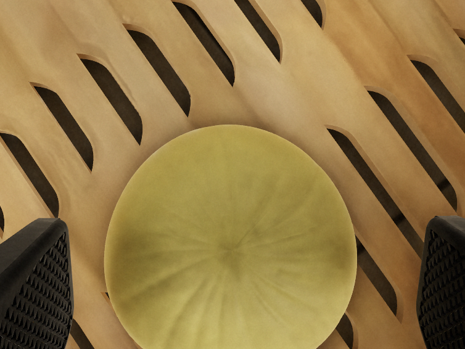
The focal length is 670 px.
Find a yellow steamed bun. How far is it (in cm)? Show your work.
Position in the image: (215, 258)
Edge pixels: (106, 236), (355, 236)
Apparent span = 355 - 106 = 249 px
Actual span ≈ 5.2 cm
Distance = focal length · actual span / apparent span = 670 · 5.2 / 249 = 14.0 cm
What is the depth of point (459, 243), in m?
0.11
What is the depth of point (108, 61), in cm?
17.1
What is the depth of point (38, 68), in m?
0.17
